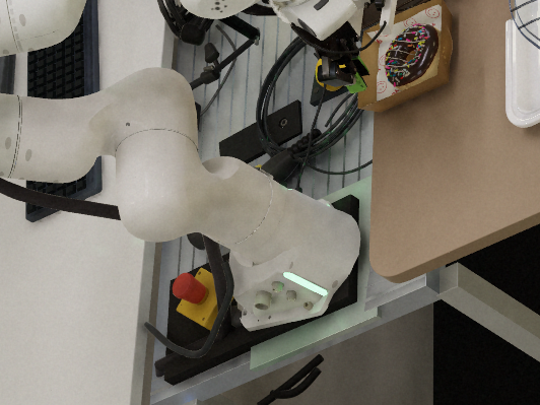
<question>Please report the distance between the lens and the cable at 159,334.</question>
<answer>About 4.65 m</answer>
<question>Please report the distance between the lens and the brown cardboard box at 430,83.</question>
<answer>About 4.28 m</answer>
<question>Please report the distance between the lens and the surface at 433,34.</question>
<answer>About 4.31 m</answer>
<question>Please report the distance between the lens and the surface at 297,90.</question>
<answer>About 4.74 m</answer>
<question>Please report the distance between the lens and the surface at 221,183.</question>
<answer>About 4.29 m</answer>
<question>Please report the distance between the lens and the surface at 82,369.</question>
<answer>About 4.73 m</answer>
